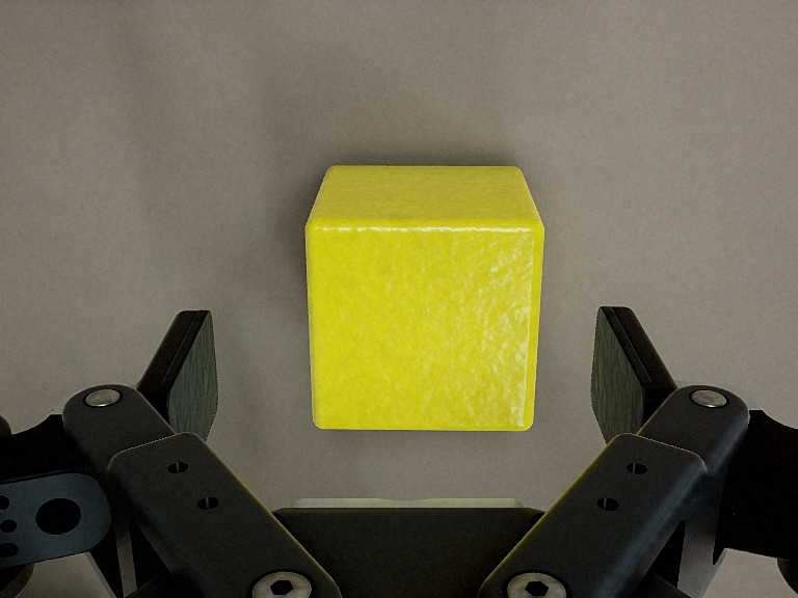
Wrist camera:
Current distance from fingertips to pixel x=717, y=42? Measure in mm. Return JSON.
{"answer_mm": 104}
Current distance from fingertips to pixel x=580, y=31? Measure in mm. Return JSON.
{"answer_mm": 86}
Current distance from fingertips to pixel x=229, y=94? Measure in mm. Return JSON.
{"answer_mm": 79}
